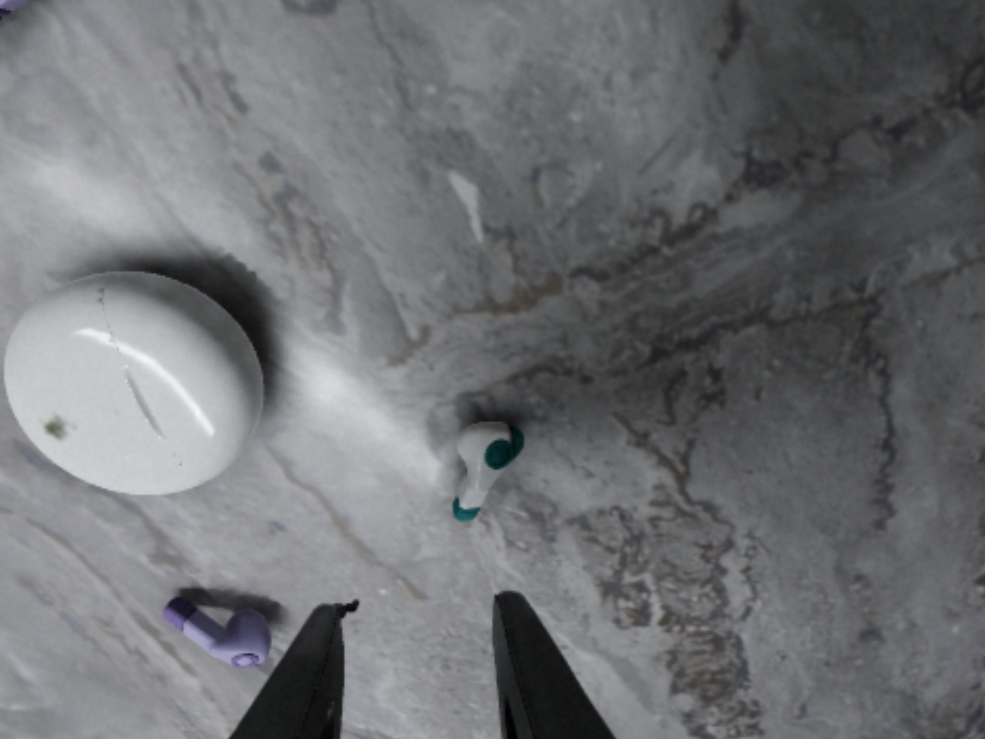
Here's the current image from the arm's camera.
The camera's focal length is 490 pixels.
Tell me if point (172, 191) is further right than the fingers. (Y/N)

N

How far is point (172, 191) displaced vertically from the end effector's aim, in the end effector frame?

Up: 72 millimeters

What's the remaining forward stroke to point (172, 191)?

Roughly 45 millimeters

